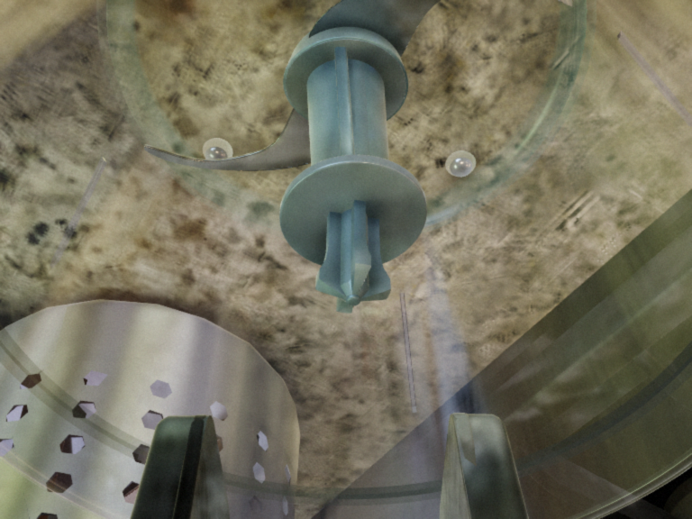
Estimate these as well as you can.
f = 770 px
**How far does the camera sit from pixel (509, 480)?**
about 8.3 centimeters

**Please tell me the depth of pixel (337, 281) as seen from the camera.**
about 12.8 centimeters

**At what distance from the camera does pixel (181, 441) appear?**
about 8.7 centimeters

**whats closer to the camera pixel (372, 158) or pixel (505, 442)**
pixel (505, 442)

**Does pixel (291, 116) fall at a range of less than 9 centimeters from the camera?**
no

